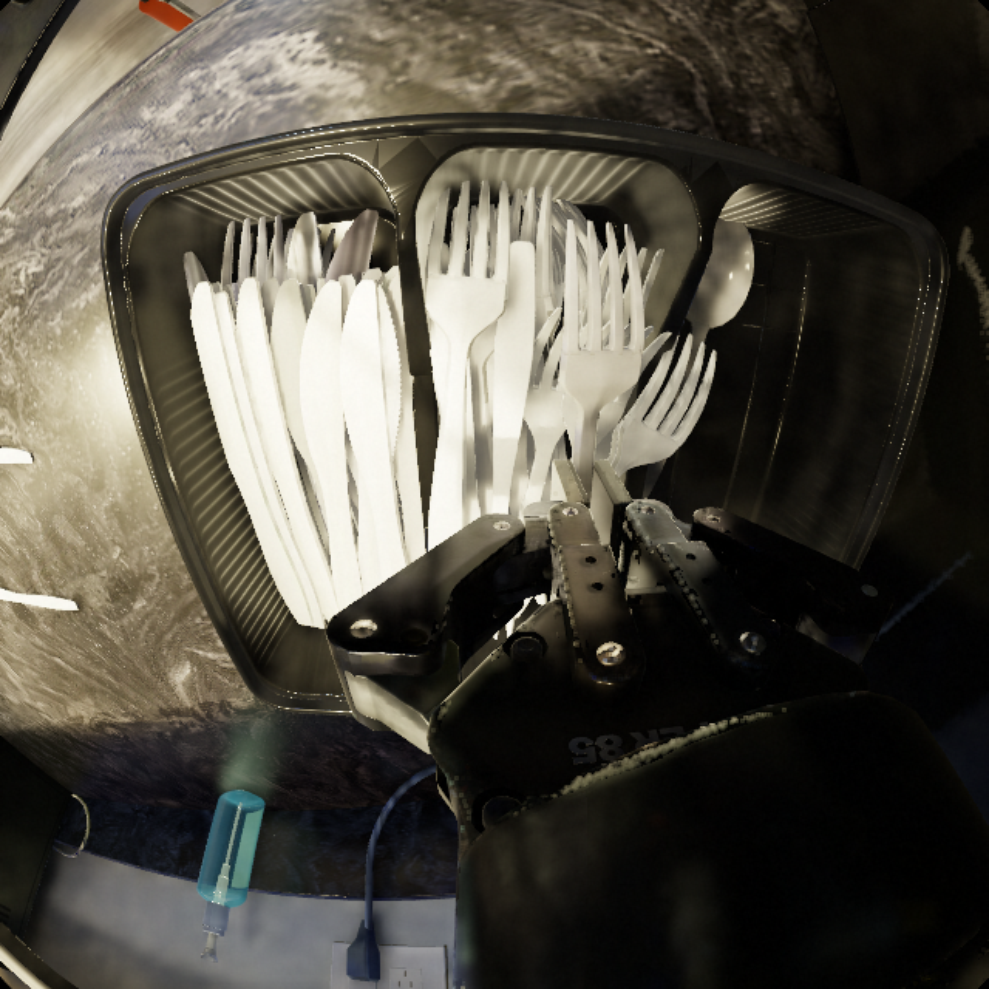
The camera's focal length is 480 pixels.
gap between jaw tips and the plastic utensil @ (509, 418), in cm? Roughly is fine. 3
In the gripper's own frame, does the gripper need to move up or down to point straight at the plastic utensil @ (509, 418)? up
